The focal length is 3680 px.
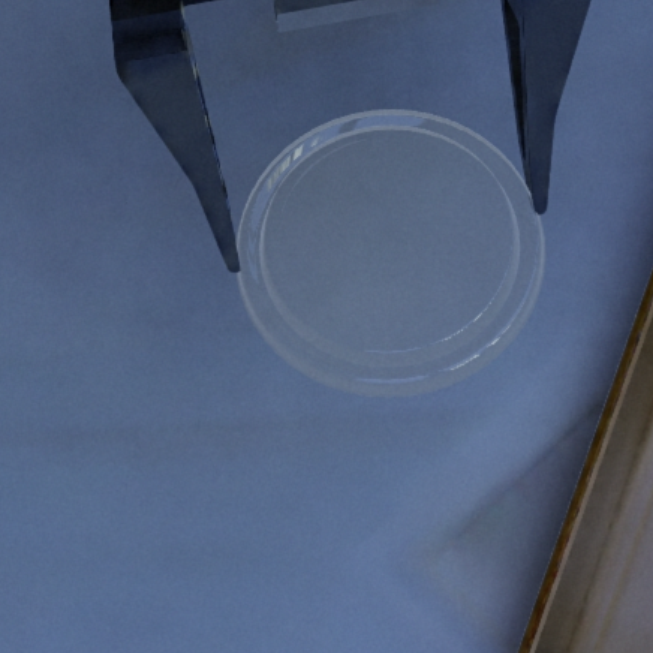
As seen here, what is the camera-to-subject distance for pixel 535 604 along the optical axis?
41.31 inches

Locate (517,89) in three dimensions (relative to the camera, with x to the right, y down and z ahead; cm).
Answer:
(5.4, -6.8, 105.1)

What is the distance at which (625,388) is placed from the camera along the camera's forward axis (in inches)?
42.67

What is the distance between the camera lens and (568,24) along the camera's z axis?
1.006m

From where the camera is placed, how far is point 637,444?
1083 mm

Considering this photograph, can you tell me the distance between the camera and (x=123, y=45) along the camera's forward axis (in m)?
1.012

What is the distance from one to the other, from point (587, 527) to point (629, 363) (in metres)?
0.050

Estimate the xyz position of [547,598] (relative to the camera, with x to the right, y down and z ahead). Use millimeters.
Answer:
(63, 77, 1050)

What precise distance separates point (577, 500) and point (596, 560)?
2.2cm

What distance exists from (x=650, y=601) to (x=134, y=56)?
8.72 inches

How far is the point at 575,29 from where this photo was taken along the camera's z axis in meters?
1.007

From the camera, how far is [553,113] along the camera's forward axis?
1.024 metres

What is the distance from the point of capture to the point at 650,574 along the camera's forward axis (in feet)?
3.504

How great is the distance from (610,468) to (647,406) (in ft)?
0.073

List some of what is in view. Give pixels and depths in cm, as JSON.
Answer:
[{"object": "clear plastic lid", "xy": [447, 276], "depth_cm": 103.4}]
